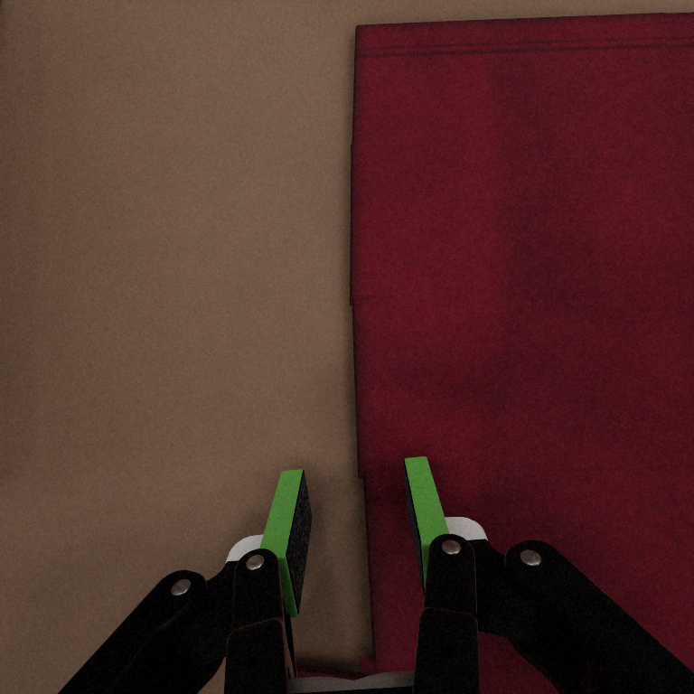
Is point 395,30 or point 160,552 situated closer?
point 160,552

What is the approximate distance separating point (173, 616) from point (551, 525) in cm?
13.4

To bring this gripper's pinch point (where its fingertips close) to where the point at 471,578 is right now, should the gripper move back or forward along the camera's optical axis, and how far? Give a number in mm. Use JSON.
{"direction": "back", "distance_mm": 58}

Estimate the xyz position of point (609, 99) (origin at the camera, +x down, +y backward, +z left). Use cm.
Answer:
(-11.2, -18.4, -11.9)

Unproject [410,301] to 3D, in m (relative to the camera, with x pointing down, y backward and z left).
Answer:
(-0.020, -0.175, -0.027)

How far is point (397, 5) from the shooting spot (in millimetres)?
207

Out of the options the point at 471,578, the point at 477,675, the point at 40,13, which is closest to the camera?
the point at 477,675

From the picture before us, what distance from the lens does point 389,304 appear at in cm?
17.5

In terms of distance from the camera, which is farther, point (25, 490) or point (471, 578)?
point (25, 490)

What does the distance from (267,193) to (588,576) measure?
0.685 feet

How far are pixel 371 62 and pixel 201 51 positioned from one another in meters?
0.090

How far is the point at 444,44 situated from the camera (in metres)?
0.195

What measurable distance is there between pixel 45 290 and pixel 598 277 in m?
0.251

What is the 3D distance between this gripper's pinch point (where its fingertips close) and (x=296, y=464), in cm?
3.0

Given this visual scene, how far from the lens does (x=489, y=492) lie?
0.160 m

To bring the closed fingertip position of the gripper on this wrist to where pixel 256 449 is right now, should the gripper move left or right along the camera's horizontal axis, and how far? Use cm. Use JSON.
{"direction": "left", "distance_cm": 4.3}

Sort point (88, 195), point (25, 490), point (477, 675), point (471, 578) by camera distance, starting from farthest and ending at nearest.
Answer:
1. point (88, 195)
2. point (25, 490)
3. point (471, 578)
4. point (477, 675)

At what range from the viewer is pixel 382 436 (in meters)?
0.166

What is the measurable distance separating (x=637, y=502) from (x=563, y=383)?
5.1cm

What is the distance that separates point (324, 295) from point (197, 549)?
0.396 ft

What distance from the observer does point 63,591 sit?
17.0cm

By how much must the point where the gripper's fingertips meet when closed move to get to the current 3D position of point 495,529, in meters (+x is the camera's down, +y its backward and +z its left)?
(0.016, -0.001, -0.054)

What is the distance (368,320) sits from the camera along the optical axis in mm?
175

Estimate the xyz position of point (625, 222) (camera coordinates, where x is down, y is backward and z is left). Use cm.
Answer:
(-5.3, -17.4, -11.9)

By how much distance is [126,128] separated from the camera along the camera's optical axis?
0.676ft

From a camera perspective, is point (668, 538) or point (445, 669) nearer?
point (445, 669)

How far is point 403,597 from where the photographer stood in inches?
6.13
